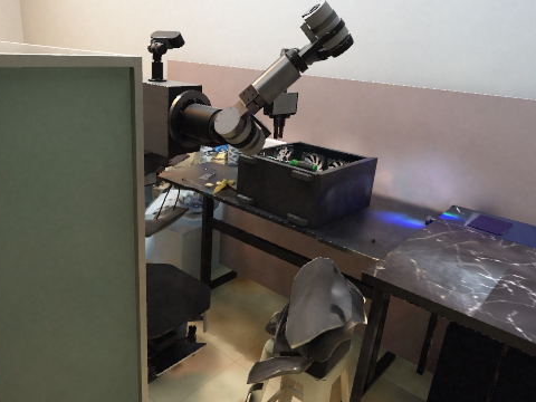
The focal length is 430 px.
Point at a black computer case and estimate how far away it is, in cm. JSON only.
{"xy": [332, 199], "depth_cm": 160.0}
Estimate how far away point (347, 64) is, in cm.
195.3
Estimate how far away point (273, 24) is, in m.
2.178
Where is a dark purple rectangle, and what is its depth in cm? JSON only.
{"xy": [488, 227], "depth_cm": 152.8}
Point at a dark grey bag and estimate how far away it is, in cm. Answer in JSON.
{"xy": [312, 347], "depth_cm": 113.6}
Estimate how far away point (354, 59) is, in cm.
192.6
